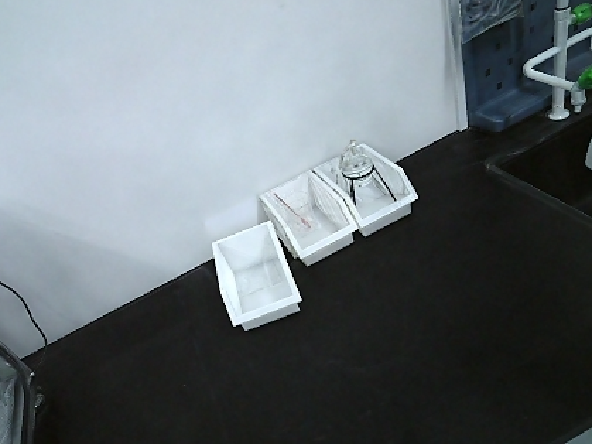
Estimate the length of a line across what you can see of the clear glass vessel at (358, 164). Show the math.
Physical size: about 8.5 cm
Edge pixels: (343, 149), (367, 173)
Size in pixels = sqrt((367 - 343)^2 + (173 - 149)^2) = 34 px
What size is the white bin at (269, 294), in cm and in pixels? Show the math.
Physical size: about 23.2 cm
Edge pixels: (237, 233), (270, 322)
Size in pixels = sqrt((270 - 237)^2 + (322 - 233)^2) = 95 px
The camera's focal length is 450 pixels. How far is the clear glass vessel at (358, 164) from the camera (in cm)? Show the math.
Depth = focal length * physical size / size in pixels = 450 * 8.5 / 34 = 112.5 cm
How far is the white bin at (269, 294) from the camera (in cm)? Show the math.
Depth = focal length * physical size / size in pixels = 450 * 23.2 / 95 = 109.9 cm
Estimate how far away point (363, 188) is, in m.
1.264
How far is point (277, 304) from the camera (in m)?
0.977
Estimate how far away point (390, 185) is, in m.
1.166
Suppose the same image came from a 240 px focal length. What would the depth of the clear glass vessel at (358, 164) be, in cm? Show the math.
Depth = focal length * physical size / size in pixels = 240 * 8.5 / 34 = 60.0 cm
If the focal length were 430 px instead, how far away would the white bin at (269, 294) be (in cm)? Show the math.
Depth = focal length * physical size / size in pixels = 430 * 23.2 / 95 = 105.0 cm
